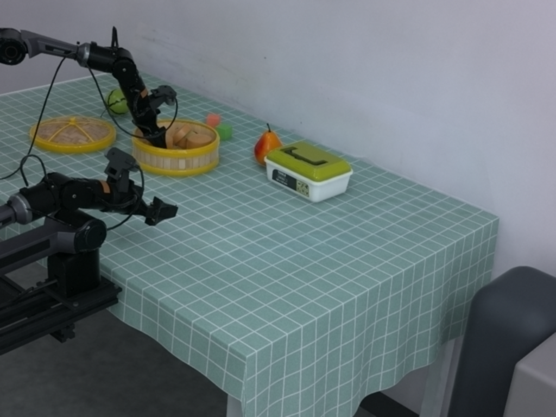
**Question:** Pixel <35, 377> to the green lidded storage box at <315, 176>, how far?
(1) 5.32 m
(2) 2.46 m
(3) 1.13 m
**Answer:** 3

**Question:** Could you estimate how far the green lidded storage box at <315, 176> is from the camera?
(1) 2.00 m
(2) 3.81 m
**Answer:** 1

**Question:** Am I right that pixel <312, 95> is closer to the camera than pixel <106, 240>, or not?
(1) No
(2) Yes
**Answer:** 1

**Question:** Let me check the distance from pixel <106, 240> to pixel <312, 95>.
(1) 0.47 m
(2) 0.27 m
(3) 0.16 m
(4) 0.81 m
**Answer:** 4

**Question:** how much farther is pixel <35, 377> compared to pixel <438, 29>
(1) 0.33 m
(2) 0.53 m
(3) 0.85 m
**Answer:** 2

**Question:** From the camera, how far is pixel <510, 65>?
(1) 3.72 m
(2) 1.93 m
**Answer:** 2

